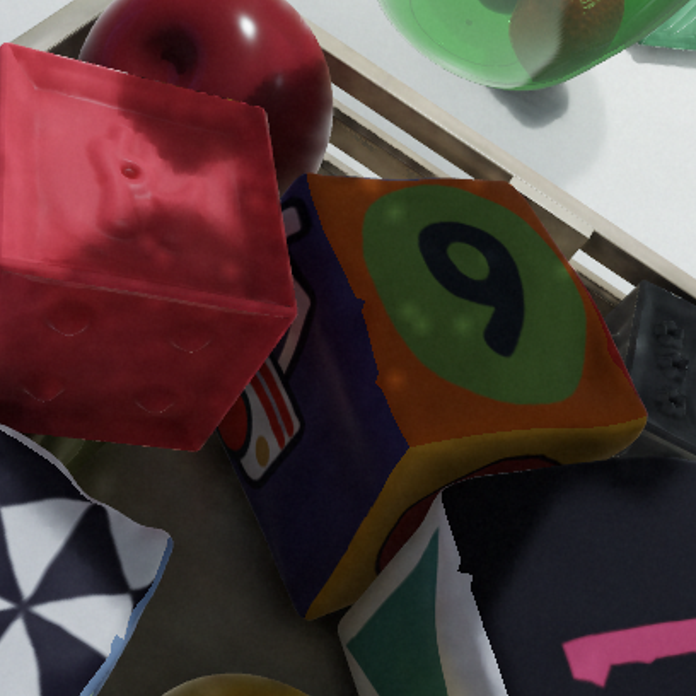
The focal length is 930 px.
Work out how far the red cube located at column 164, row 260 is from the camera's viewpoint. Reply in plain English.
16.6 cm, roughly.
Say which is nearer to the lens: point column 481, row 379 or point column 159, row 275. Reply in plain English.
Point column 159, row 275 is closer to the camera.
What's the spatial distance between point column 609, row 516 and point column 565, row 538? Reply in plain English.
I'd say 1.3 cm.
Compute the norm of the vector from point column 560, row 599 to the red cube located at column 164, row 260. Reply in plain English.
Best guess: 10.1 cm.
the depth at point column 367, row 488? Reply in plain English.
It's 20.6 cm away.
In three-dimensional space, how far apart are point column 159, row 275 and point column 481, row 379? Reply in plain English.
About 8.0 cm apart.
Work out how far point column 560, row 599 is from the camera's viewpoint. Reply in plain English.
Maybe 18.6 cm.
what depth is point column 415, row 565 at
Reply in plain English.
Looks like 20.4 cm.
